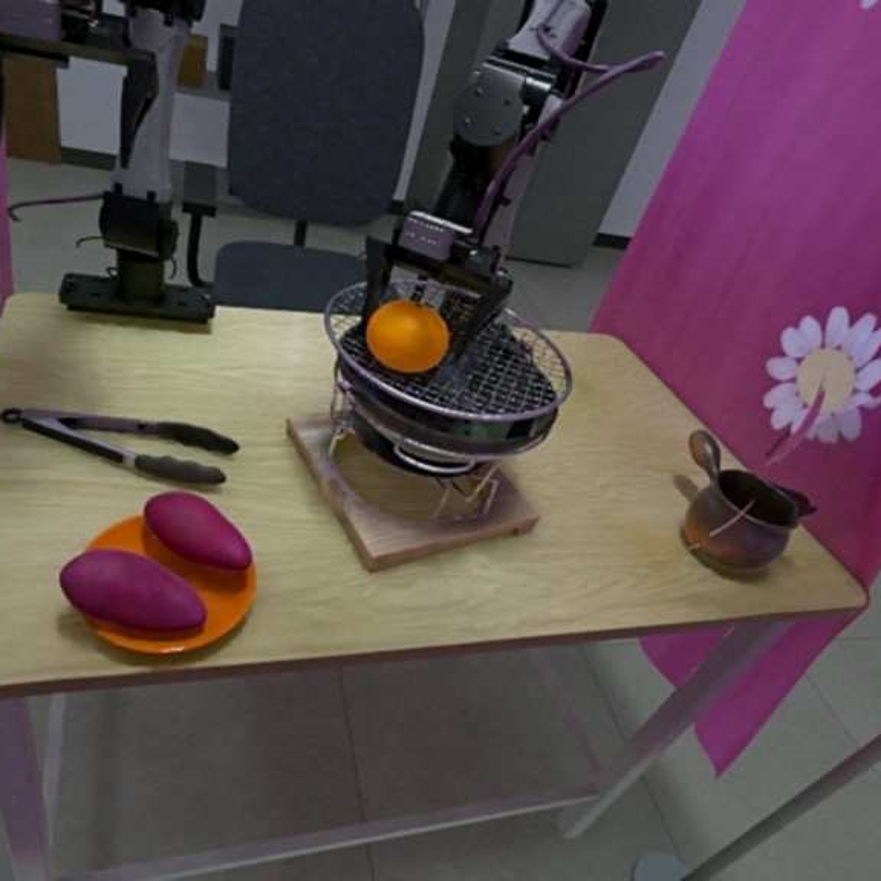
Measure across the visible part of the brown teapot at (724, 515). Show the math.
Actual size ~ 11.8 cm
Opposite edges: (700, 553), (752, 473)
Size in pixels = sqrt((752 - 700)**2 + (553 - 473)**2) = 95 px
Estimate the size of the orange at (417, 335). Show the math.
Actual size ~ 7.3 cm
Opposite edges: (367, 335), (448, 335)
Size in pixels = 448 - 367 = 81 px
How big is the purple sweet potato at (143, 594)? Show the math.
Actual size ~ 11.8 cm
Opposite edges: (61, 570), (207, 614)
Size in pixels = sqrt((207 - 61)**2 + (614 - 570)**2) = 152 px
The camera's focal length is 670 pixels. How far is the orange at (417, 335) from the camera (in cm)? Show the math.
Distance from the camera = focal length * actual size / size in pixels = 670 * 7.3 / 81 = 60.4 cm
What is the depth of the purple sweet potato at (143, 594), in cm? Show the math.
Distance from the camera = focal length * actual size / size in pixels = 670 * 11.8 / 152 = 52.0 cm
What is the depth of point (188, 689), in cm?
131.5
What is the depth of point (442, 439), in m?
0.606
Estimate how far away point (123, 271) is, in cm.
86.6
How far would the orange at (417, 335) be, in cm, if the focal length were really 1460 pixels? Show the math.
Distance from the camera = focal length * actual size / size in pixels = 1460 * 7.3 / 81 = 131.6 cm
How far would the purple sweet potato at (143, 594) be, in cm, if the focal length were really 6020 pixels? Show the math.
Distance from the camera = focal length * actual size / size in pixels = 6020 * 11.8 / 152 = 467.3 cm
